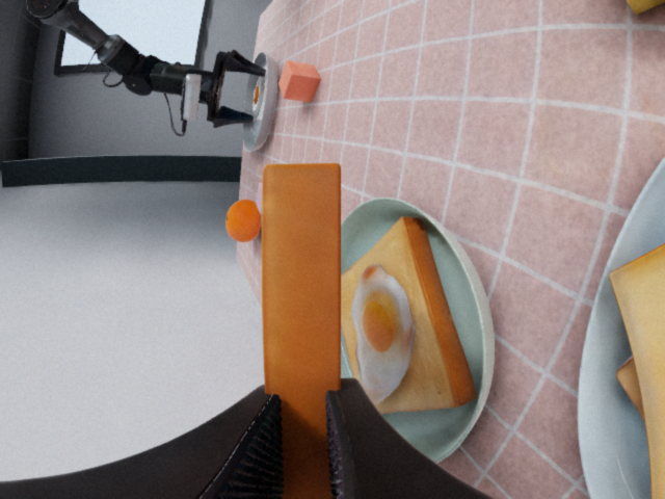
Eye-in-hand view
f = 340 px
camera range to the grey plate seen at [261, 131]	49.4 cm
point [49, 227] depth (from camera)	84.2 cm
estimated depth of the orange block seen at [303, 82]	33.3 cm
further back: point [541, 109] or the orange fruit seen at [240, 230]	the orange fruit seen at [240, 230]
